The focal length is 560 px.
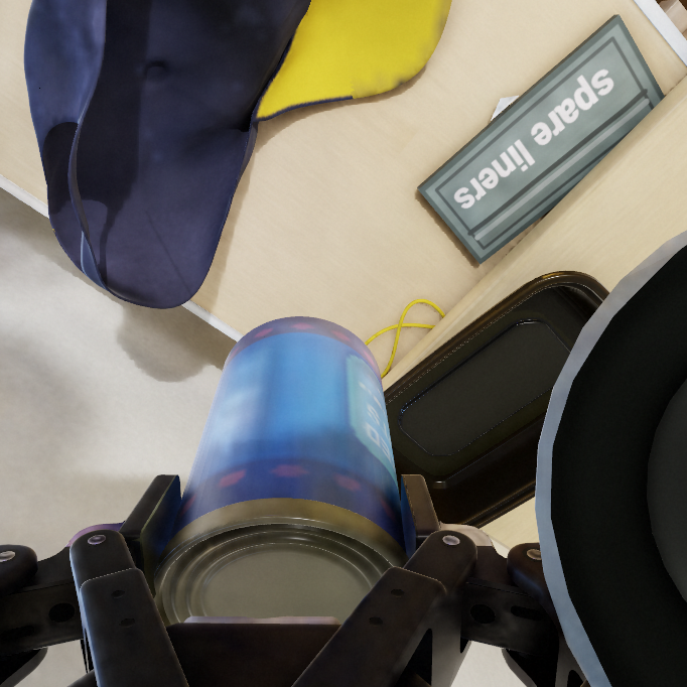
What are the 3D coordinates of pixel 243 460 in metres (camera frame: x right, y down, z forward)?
(-0.028, 0.033, 0.157)

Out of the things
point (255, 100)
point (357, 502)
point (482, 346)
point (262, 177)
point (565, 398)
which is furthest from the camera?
point (482, 346)

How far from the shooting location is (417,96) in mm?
367

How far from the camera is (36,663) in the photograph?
12.3cm

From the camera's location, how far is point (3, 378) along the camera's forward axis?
393 mm

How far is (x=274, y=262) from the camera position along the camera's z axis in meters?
0.419

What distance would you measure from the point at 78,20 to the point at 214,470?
0.602 ft

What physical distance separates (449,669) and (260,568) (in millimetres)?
55

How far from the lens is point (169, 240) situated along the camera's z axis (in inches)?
13.12

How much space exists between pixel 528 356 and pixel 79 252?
1.010 feet

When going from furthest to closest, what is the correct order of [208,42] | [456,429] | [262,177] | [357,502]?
[456,429]
[262,177]
[208,42]
[357,502]

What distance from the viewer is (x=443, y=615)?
0.355ft

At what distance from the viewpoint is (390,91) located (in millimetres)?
365

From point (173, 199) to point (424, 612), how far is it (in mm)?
300

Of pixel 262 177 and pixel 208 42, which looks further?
pixel 262 177

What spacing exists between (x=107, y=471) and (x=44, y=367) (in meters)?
0.100

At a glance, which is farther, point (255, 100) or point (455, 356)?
point (455, 356)

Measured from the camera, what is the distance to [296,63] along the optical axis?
0.349 metres

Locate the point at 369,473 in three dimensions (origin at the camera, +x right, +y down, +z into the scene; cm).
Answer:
(0.7, 3.8, 16.3)

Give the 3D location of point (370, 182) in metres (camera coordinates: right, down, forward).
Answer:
(0.018, -0.112, 0.393)

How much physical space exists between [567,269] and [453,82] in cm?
14.5

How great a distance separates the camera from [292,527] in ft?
0.458

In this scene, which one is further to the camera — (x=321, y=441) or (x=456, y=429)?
(x=456, y=429)
